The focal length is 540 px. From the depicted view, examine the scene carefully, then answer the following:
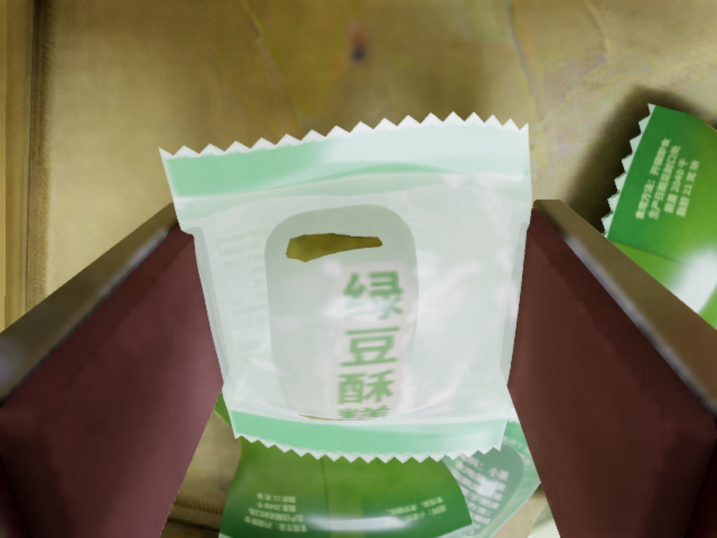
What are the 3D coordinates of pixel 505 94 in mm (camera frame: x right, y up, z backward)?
(25, 30, -93)

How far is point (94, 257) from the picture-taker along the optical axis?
10.7 cm

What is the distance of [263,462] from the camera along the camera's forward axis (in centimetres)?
10.7

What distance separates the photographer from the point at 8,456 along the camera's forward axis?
0.114 ft

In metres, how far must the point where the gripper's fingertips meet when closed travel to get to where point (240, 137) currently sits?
0.040

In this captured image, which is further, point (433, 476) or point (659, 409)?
point (433, 476)

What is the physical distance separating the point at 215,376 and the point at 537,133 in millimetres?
68

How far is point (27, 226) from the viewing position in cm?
10.3

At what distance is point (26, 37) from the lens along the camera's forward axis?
0.285 ft

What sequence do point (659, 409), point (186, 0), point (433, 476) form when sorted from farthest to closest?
point (433, 476), point (186, 0), point (659, 409)

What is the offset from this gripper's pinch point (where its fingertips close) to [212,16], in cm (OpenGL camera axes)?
(-2.4, 4.4, -1.2)

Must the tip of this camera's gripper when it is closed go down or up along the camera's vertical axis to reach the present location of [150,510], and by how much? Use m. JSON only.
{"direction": "down", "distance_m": 0.020}

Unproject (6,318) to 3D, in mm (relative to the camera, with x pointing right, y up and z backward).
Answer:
(-69, -10, -105)

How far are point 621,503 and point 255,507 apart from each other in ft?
0.291

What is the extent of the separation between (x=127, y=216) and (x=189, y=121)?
0.023 meters

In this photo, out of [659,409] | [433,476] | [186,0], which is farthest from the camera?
[433,476]

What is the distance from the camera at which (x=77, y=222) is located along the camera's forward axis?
4.08 inches

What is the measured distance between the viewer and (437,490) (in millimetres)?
112

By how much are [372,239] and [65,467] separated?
3.5 cm

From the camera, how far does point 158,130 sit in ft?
0.314

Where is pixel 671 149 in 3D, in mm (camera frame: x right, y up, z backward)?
(51, 19, -88)

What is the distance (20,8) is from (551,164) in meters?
0.092

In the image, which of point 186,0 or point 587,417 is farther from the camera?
point 186,0

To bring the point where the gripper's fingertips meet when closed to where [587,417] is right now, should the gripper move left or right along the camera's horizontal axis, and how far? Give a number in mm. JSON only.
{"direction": "right", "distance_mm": 18}

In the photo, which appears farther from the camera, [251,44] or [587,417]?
[251,44]

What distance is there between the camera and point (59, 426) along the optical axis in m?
0.036

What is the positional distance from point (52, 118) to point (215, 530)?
0.352ft
